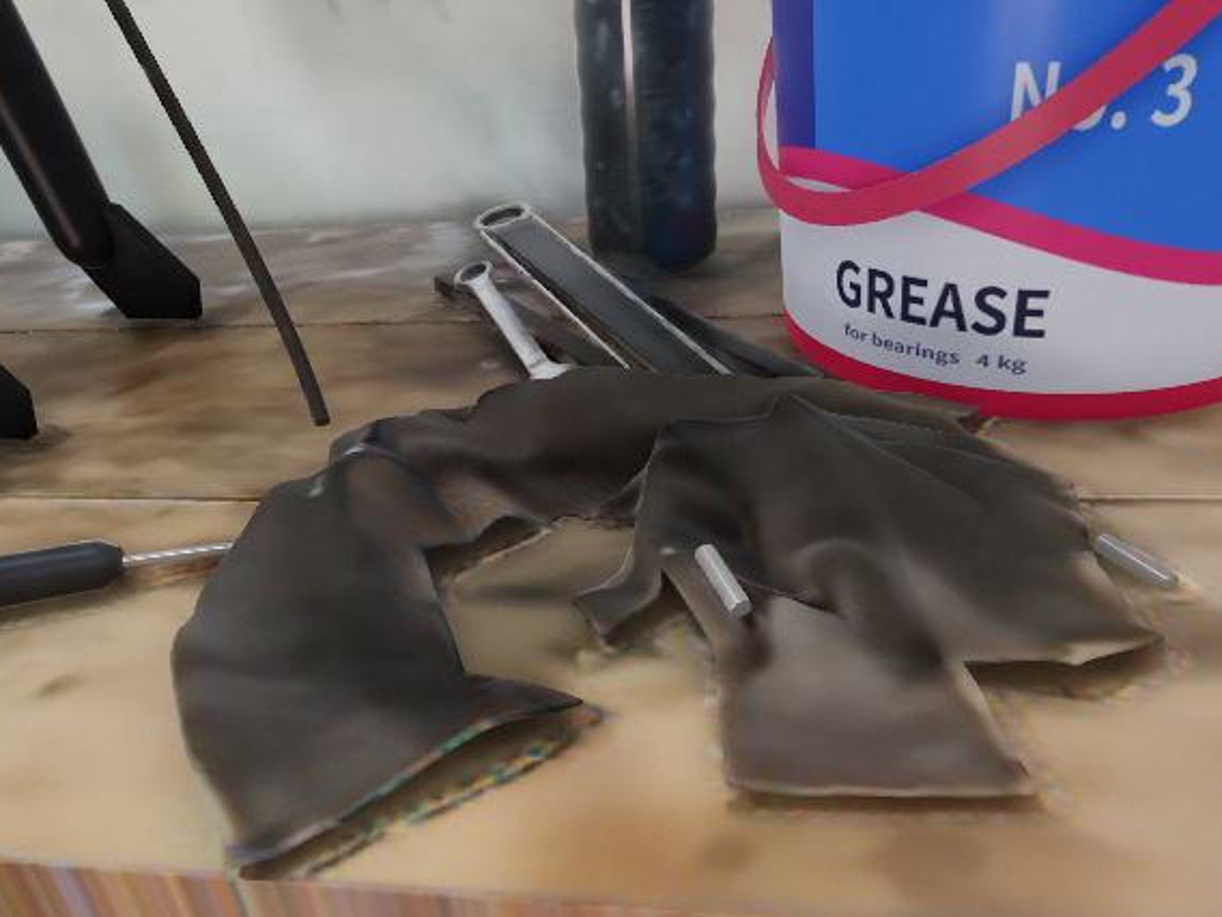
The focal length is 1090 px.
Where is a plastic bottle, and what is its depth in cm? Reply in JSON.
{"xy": [644, 110], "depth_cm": 44.2}
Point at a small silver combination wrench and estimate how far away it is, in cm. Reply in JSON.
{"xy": [495, 302], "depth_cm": 43.5}
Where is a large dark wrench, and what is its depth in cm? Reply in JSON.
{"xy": [668, 354], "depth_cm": 38.6}
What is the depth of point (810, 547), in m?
0.267
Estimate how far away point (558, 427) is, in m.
0.326
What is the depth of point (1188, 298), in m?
0.315
